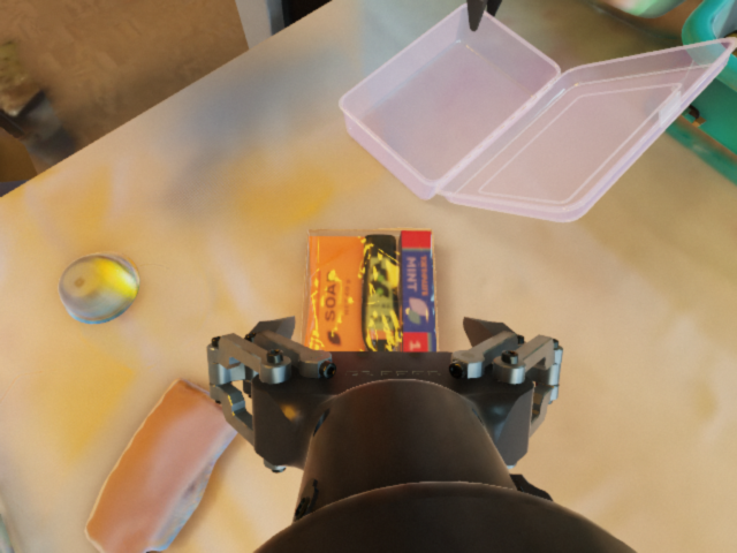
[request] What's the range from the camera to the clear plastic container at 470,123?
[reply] 32.4cm
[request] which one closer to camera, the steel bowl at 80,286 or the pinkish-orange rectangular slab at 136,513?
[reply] The pinkish-orange rectangular slab
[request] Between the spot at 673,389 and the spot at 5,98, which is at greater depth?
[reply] The spot at 5,98
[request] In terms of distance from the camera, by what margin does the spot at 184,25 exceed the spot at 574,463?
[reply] 101.5cm
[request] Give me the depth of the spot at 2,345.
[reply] 26.5cm
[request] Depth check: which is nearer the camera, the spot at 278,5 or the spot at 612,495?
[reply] The spot at 612,495
